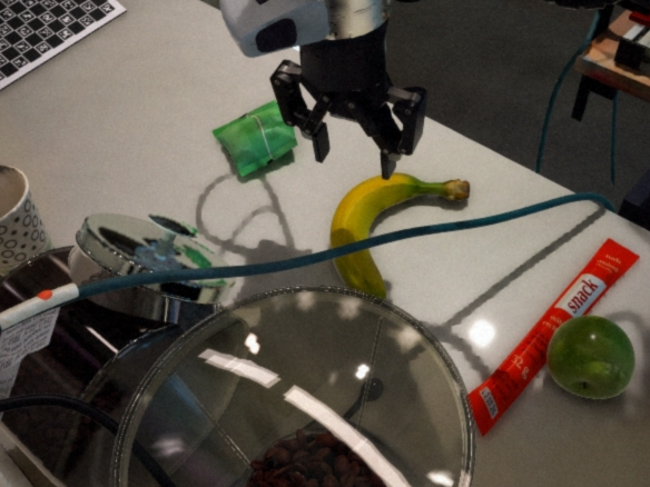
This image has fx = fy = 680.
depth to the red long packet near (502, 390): 24 inches.
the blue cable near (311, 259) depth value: 21 inches.
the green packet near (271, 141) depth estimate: 32 inches.
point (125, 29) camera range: 40 inches.
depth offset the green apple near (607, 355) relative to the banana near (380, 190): -7 inches.
